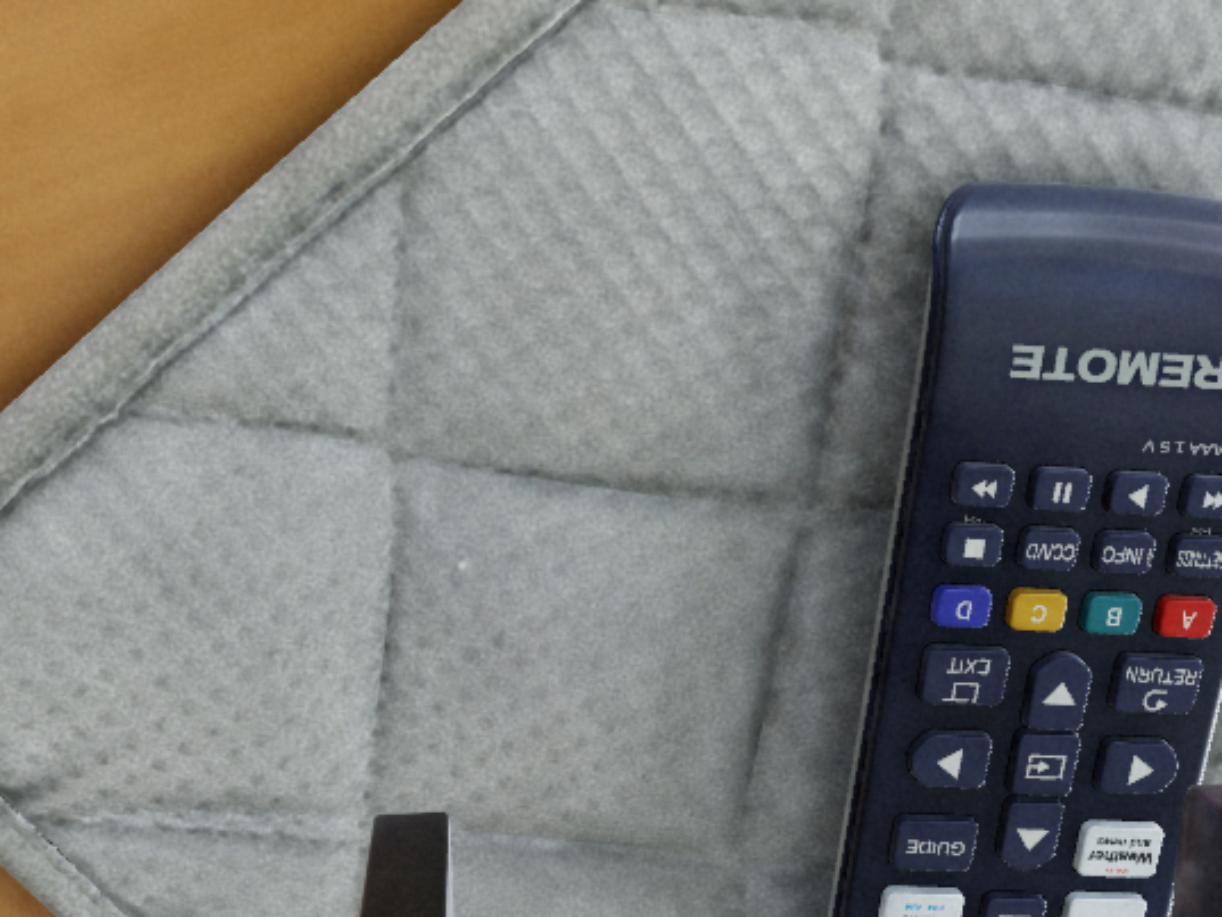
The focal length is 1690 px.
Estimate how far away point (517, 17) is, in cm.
19.2
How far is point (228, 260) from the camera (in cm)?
20.0
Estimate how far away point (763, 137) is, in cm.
19.6
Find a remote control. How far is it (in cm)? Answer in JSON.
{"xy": [1004, 681], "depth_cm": 20.1}
